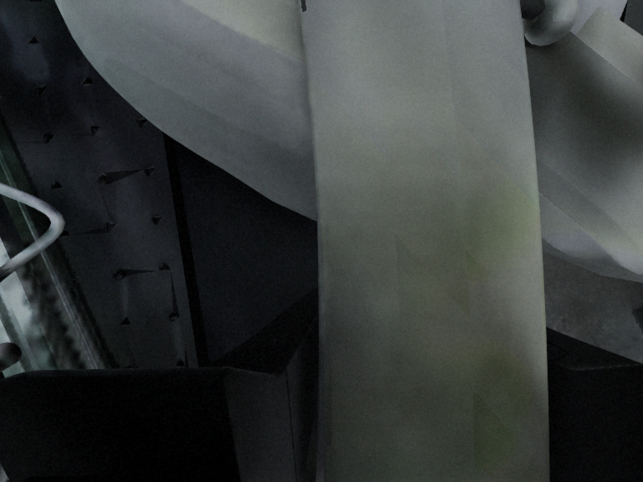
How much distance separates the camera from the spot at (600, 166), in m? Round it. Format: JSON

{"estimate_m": 0.06}

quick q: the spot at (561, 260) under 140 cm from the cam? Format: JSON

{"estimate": true}

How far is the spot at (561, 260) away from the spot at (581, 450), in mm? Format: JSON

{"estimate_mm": 1090}

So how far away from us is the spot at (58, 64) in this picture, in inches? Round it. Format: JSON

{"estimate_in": 7}

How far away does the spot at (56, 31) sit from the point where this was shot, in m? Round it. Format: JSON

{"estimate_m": 0.17}

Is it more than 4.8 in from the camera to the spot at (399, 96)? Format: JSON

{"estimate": false}

